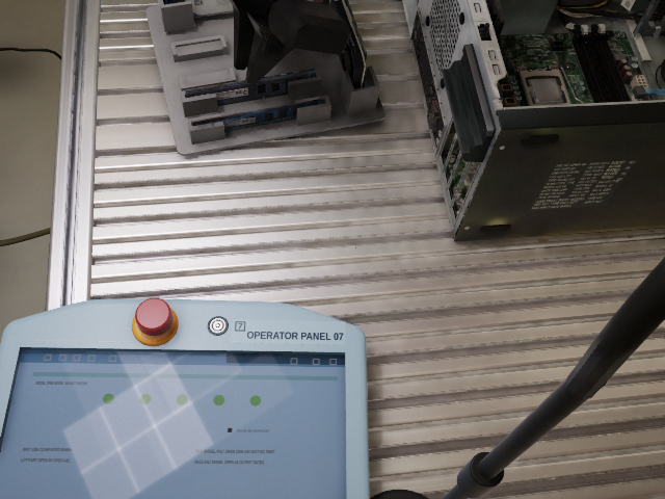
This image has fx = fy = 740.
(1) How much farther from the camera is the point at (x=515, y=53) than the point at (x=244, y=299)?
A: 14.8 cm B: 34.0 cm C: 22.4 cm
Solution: A
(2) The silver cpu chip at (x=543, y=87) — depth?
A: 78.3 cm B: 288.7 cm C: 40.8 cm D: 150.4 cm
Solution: A
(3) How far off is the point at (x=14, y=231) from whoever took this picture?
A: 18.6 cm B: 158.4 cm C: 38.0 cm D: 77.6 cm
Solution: B
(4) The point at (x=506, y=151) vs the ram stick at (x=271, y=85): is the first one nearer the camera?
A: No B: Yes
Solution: B
